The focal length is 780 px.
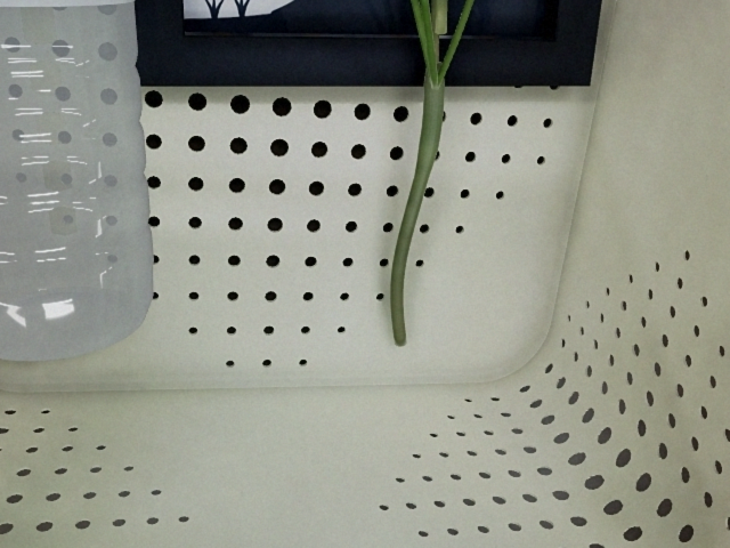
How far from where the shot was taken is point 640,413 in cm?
26.5

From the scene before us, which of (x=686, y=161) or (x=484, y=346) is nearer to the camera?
(x=686, y=161)

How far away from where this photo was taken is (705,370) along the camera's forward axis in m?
0.234

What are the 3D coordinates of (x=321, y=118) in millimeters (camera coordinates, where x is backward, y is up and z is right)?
(-281, 56, -16)

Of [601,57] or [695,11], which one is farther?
[601,57]

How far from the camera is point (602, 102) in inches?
11.25

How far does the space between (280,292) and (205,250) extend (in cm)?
3.2

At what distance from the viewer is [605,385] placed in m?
0.354

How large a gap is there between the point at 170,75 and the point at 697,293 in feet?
0.573

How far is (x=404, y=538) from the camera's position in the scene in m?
0.243

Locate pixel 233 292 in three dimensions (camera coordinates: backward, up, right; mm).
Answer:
(-299, -7, -50)

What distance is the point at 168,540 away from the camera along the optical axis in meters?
0.231

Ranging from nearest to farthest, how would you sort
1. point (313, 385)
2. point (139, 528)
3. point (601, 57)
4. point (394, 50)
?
point (139, 528)
point (394, 50)
point (601, 57)
point (313, 385)

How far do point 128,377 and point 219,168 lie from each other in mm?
88

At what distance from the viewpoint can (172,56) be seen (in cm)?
24.2

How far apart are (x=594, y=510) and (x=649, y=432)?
0.032 m

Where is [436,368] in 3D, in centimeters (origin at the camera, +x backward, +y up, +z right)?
(-32.4, -3.9, 2.9)

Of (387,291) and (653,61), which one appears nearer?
(653,61)

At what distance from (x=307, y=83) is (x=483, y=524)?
0.501 ft

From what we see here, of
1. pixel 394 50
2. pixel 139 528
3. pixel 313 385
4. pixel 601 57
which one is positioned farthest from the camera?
pixel 313 385

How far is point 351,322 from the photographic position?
0.308 metres

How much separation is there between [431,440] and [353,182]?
0.324 ft

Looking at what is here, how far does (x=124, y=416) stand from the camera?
0.922 ft
